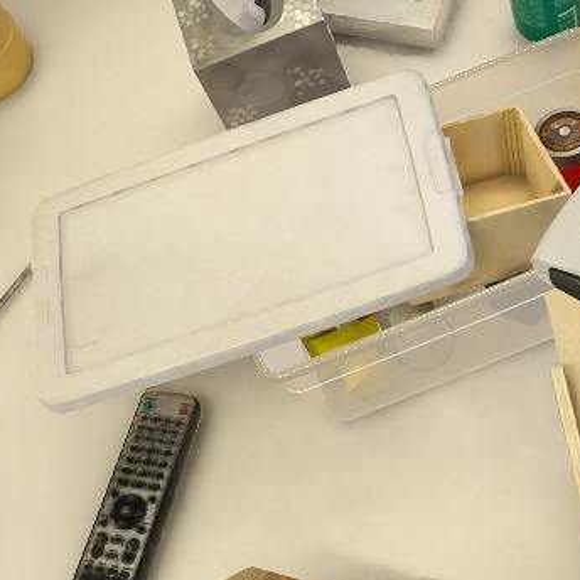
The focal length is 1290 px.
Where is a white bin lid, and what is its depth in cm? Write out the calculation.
Pixel: (228, 273)
Edge pixels: (33, 312), (456, 167)
Span in pixels = √((456 - 33)² + (312 - 167)²) = 447 px
Actual span ≈ 33.6 cm
Distance from the camera = focal length · actual span / span in pixels = 1290 · 33.6 / 447 = 97.0 cm
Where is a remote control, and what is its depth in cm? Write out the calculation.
Pixel: (125, 550)
Edge pixels: (101, 504), (163, 527)
Span in pixels = √((163 - 101)² + (527 - 504)²) = 66 px
Actual span ≈ 5.3 cm
Distance from the camera = focal length · actual span / span in pixels = 1290 · 5.3 / 66 = 103.6 cm
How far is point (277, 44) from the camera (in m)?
1.031
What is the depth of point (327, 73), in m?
1.074
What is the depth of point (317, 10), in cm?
102.9
